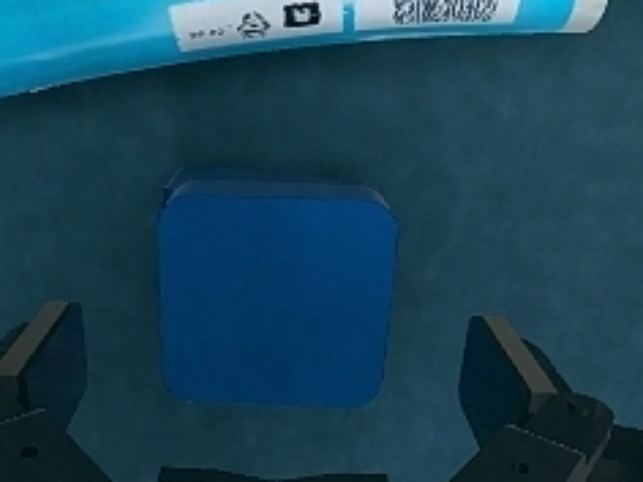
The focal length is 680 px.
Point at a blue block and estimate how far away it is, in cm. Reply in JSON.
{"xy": [241, 262], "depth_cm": 17.8}
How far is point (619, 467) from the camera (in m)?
0.10
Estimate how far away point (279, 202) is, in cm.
17.1
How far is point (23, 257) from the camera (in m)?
0.24
